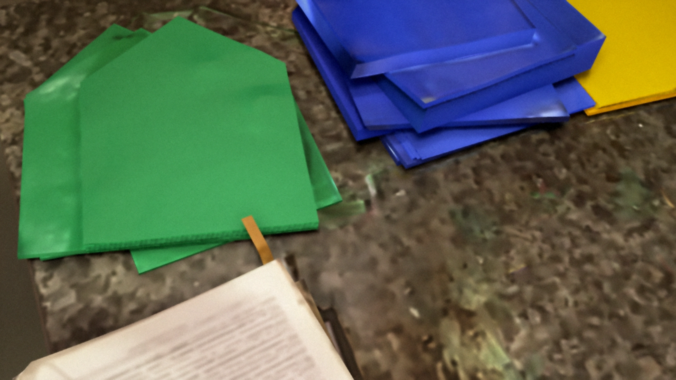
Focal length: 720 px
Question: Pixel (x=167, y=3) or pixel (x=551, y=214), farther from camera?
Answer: That would be pixel (x=167, y=3).

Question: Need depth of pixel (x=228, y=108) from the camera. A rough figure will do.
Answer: Estimated at 45 cm.

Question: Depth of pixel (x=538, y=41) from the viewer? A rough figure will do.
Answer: 45 cm or so.

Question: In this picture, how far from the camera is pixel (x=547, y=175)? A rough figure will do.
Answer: Estimated at 46 cm.

